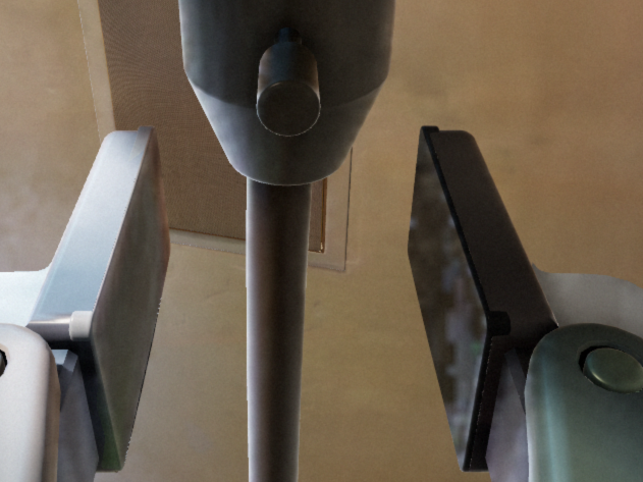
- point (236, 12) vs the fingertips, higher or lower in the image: Higher.
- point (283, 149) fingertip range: 51 millimeters.
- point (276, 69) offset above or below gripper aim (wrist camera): 9 millimeters up.
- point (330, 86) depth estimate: 144 millimeters.
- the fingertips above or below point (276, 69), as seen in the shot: Below.
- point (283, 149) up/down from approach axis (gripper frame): 21 millimeters down.
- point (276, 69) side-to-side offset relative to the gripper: 2 millimeters left.
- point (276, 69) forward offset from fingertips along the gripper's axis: 19 millimeters.
